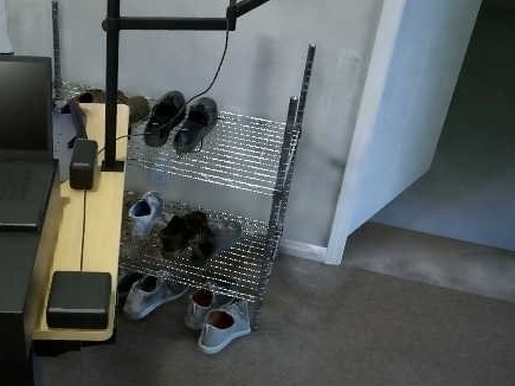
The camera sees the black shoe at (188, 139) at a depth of 6.8 feet.
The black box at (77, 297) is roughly 0.4 feet across.
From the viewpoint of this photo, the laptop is 4.5 feet away.
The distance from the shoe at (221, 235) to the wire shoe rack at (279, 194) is 1.5 feet.
